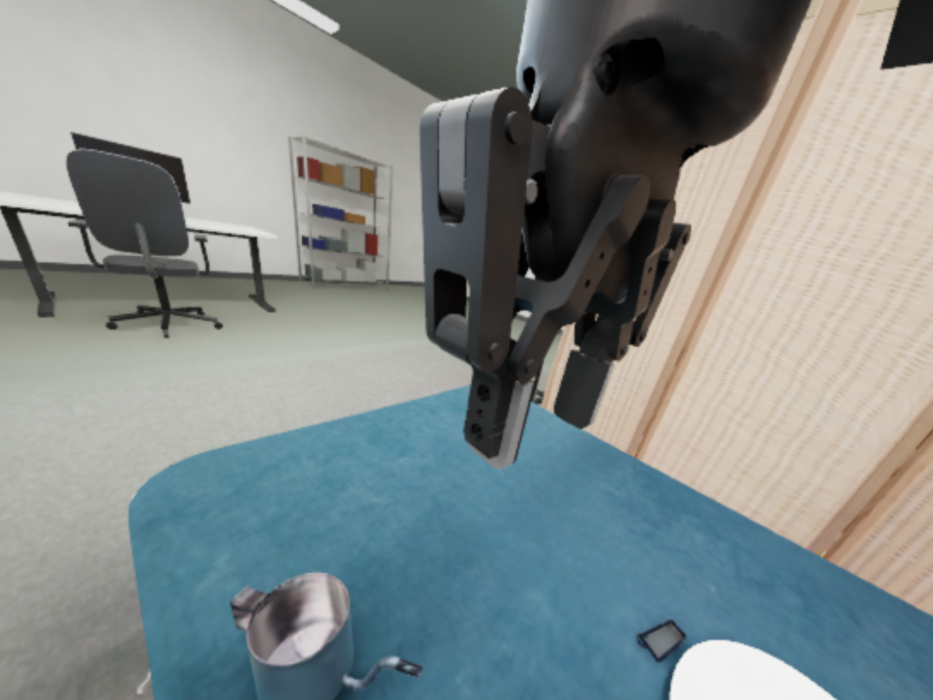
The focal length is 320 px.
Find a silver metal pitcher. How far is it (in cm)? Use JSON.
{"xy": [300, 675], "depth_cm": 22.0}
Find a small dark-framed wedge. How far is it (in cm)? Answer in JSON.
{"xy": [664, 637], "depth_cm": 34.2}
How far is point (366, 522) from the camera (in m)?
0.414
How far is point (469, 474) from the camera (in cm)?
53.4
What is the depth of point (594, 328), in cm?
16.1
